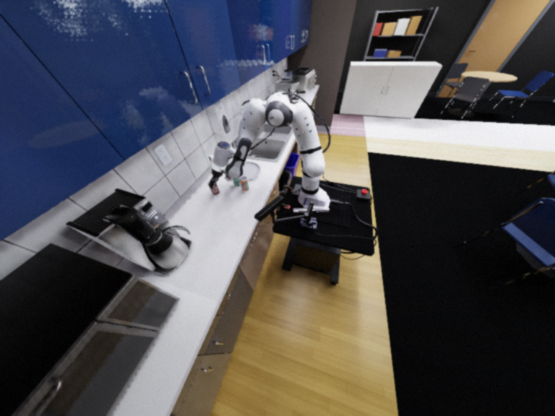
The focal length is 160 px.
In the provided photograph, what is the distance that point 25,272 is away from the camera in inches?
21.04

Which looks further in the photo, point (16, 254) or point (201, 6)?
point (201, 6)

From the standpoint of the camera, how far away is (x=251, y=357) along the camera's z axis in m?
1.26

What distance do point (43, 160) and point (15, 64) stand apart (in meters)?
0.18

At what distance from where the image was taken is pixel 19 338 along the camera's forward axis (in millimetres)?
420

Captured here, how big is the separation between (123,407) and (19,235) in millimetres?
695

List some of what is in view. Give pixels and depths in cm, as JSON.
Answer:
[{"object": "coffee carafe", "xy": [165, 252], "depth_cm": 77.8}, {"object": "cupboard door", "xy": [205, 24], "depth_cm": 70.3}, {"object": "cabinet door", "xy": [202, 395], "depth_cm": 85.5}]

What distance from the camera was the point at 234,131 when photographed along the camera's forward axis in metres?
1.74

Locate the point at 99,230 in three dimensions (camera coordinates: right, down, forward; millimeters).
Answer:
(-659, 84, 602)

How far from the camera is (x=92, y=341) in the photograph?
17.23 inches

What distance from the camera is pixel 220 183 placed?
4.298ft

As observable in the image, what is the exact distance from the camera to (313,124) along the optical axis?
772 mm

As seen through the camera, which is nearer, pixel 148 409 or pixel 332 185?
pixel 148 409

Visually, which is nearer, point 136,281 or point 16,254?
point 136,281

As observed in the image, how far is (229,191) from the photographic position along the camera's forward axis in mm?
1245

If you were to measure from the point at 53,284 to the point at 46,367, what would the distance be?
0.796 ft

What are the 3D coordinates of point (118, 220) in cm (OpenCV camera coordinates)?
(-61.0, 4.8, 62.4)

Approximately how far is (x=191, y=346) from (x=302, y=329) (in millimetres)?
1014
